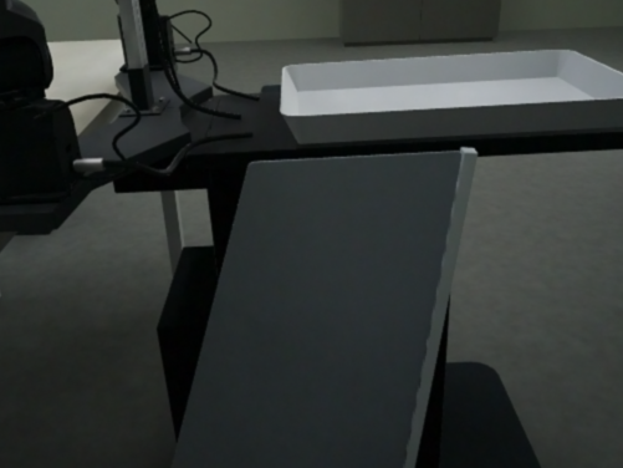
Point (x=430, y=238) is at a depth of 789 mm.
The actual distance between point (x=412, y=214) and point (x=148, y=44) is close to 623 mm.
Point (x=87, y=126) has a depth from the camera of 974 mm.
Point (x=244, y=439) lies at a distance from point (x=430, y=238) of about 408 mm.
The estimated distance from point (x=87, y=126) to point (x=322, y=138) is 410 mm.
